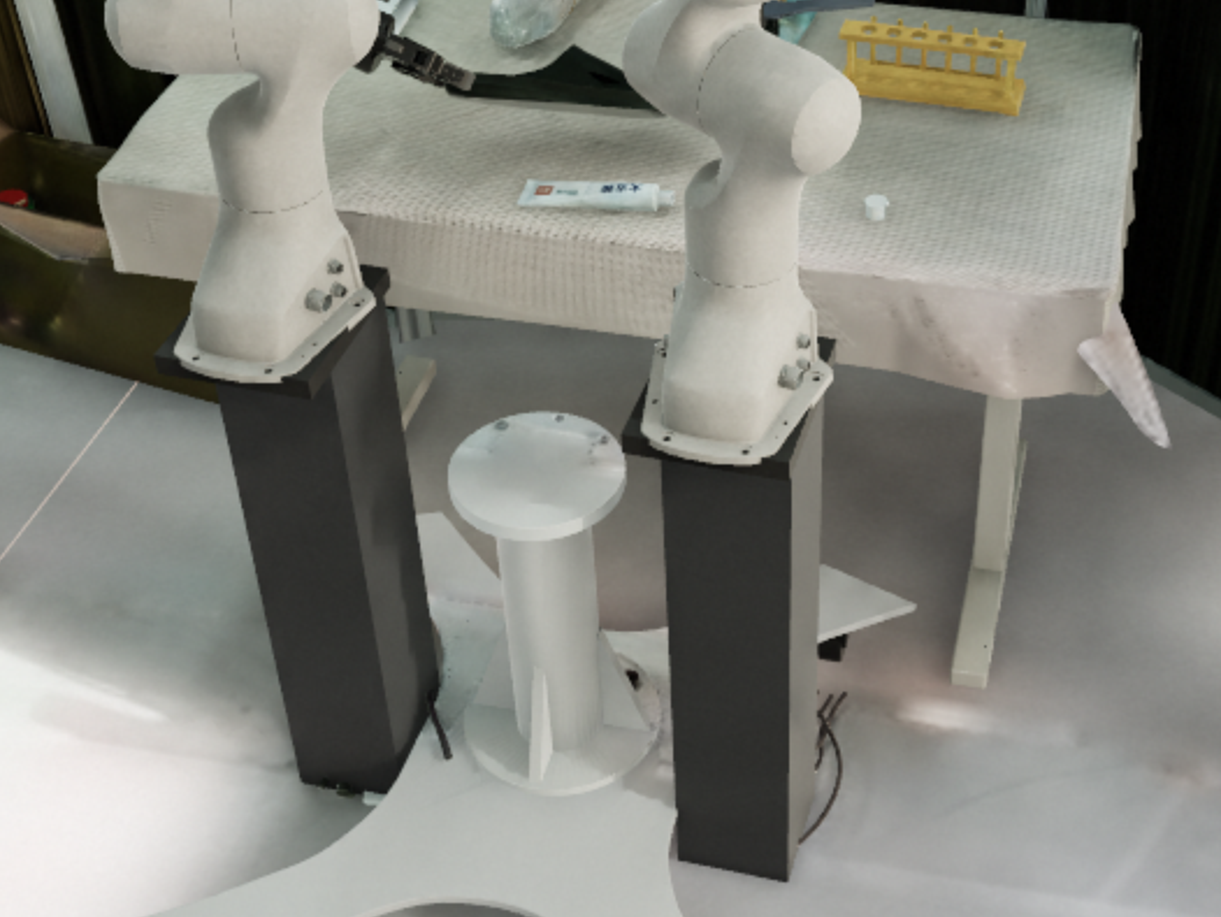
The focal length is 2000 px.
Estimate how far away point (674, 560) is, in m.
2.158
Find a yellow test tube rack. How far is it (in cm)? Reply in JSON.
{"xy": [945, 91], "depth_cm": 251.0}
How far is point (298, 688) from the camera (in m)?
2.442
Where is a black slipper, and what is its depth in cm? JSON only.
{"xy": [553, 91], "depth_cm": 232.8}
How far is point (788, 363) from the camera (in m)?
1.984
